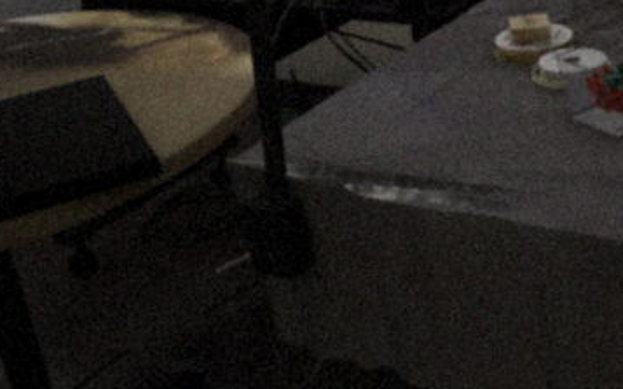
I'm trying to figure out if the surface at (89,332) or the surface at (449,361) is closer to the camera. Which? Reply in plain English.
Weighing the surface at (89,332) against the surface at (449,361) for camera distance, the nearer is the surface at (449,361).

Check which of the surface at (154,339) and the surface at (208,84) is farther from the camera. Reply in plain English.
Of the pair the surface at (154,339) and the surface at (208,84), the one farther out is the surface at (154,339).

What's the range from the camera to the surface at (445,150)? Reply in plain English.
From the viewpoint of this photo, the surface at (445,150) is 1.20 metres away.

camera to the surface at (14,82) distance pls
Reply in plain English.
From where the picture was taken, the surface at (14,82) is about 1.73 metres away.

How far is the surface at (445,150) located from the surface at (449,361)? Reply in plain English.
Going straight from the surface at (445,150) to the surface at (449,361) covers 0.22 metres.

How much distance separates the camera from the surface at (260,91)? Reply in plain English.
The surface at (260,91) is at a depth of 1.17 metres.

